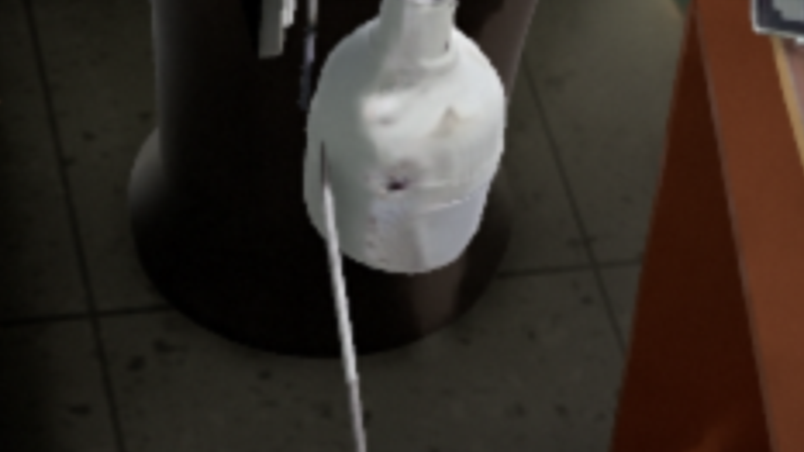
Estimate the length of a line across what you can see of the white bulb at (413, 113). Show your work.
Actual size: about 7.2 cm
Edges: (319, 82), (503, 144)
Size in pixels = sqrt((503 - 319)^2 + (144 - 82)^2) = 194 px
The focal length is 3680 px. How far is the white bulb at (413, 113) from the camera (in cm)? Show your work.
Depth = focal length * actual size / size in pixels = 3680 * 7.2 / 194 = 136.6 cm
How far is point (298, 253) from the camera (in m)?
2.286
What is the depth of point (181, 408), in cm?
228.7
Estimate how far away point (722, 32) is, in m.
1.866
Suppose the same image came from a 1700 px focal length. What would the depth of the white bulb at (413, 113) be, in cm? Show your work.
Depth = focal length * actual size / size in pixels = 1700 * 7.2 / 194 = 63.1 cm
